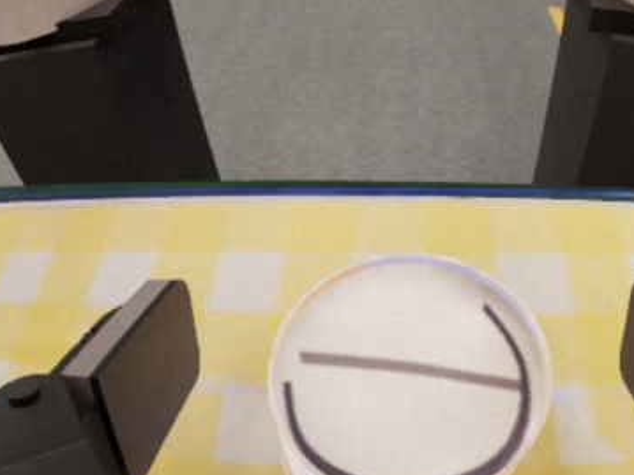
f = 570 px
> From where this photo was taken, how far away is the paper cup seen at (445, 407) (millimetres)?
Estimated at 100 millimeters.
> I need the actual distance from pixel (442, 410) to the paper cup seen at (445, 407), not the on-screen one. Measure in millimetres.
My estimate is 1 millimeter.
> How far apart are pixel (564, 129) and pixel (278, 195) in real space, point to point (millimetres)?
Looks like 320 millimeters.
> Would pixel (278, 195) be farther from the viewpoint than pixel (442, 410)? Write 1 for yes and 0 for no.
1
